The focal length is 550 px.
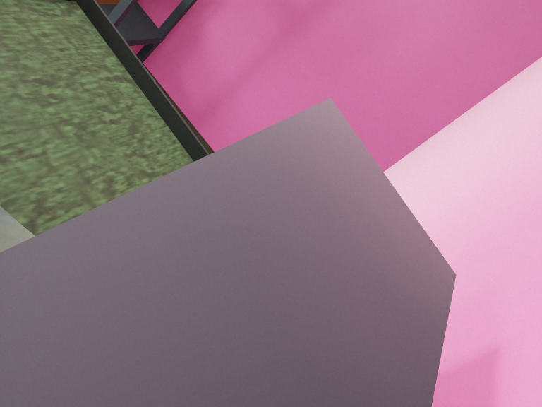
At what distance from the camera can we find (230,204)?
0.160 meters

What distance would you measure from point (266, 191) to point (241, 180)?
12 mm

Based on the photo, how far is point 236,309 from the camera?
13.7cm

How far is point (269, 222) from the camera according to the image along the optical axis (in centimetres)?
17.1

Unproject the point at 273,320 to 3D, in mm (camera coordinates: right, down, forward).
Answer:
(1, 31, 147)

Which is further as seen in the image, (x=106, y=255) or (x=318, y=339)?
(x=318, y=339)

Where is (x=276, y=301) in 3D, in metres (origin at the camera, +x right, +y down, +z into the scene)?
(0.002, 0.027, 0.152)

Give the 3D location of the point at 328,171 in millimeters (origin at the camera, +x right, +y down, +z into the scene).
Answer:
(24, -13, 228)

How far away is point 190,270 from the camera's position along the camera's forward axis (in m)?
0.132

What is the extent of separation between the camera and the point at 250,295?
14.5cm

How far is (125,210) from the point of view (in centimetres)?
12.6

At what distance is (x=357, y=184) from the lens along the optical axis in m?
0.246

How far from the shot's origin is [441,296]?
9.90 inches

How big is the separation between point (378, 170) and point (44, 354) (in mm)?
211

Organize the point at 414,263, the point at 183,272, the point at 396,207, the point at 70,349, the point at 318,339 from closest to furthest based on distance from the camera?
1. the point at 70,349
2. the point at 183,272
3. the point at 318,339
4. the point at 414,263
5. the point at 396,207

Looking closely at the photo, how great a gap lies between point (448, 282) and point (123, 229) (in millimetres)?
193

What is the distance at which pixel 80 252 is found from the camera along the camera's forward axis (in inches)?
4.34

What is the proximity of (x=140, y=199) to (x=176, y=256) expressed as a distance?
0.016 m

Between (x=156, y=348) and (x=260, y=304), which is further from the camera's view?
(x=260, y=304)

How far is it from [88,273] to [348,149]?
173mm

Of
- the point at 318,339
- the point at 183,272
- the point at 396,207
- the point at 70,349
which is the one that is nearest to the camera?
the point at 70,349

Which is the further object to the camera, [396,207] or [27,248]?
[396,207]

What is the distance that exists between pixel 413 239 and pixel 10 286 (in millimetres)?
203
